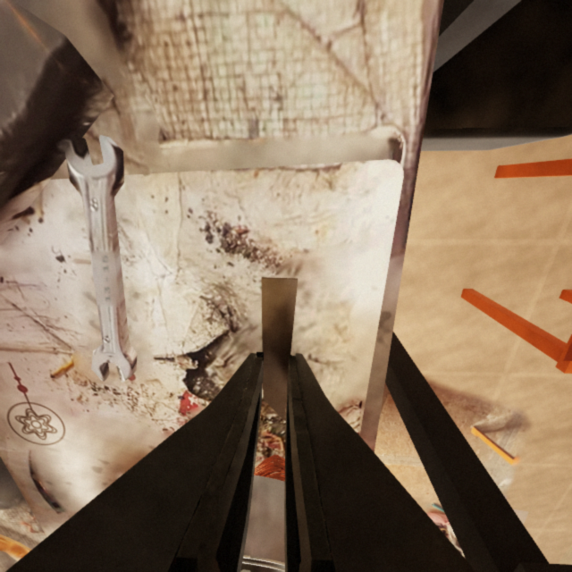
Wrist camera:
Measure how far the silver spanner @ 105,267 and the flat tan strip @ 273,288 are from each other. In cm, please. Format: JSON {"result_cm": 7.8}
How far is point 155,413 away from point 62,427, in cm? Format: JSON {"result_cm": 6.2}
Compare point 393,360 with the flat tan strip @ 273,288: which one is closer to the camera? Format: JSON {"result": "flat tan strip @ 273,288"}
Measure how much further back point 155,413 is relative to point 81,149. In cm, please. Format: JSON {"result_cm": 5.3}
